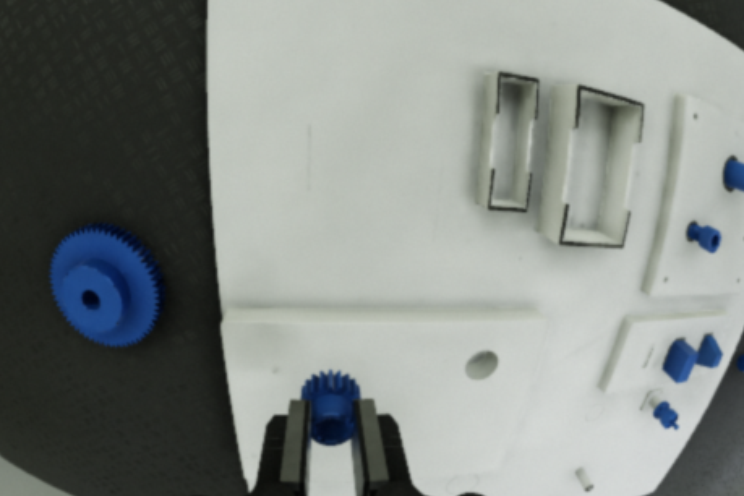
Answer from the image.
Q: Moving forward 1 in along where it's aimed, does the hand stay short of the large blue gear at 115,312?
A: Yep.
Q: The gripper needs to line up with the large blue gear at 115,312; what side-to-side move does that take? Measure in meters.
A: 0.095 m left, more or less.
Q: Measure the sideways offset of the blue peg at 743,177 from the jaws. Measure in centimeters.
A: Should be 22.4 cm right.
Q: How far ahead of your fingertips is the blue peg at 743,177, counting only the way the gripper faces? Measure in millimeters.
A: Around 39 mm to go.
